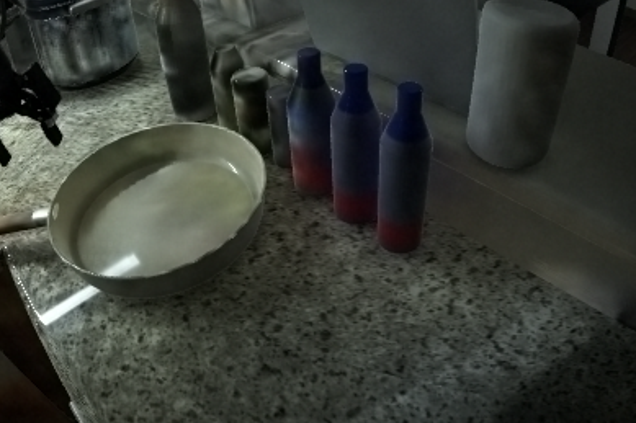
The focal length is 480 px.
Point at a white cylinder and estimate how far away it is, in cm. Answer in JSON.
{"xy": [520, 38], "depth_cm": 38.9}
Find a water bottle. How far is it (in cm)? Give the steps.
Position in the image: (406, 224)
Opposite edges: (379, 166), (429, 168)
Size in the image = sqrt((429 - 379)**2 + (168 - 166)**2) = 50 px
Physical size ~ 5.0 cm
Distance from the camera = focal length * physical size / size in the image = 480 * 5.0 / 50 = 48.0 cm
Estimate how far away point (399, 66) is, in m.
0.571
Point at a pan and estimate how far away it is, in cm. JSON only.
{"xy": [110, 231], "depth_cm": 54.9}
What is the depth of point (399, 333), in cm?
46.4
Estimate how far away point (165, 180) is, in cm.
63.1
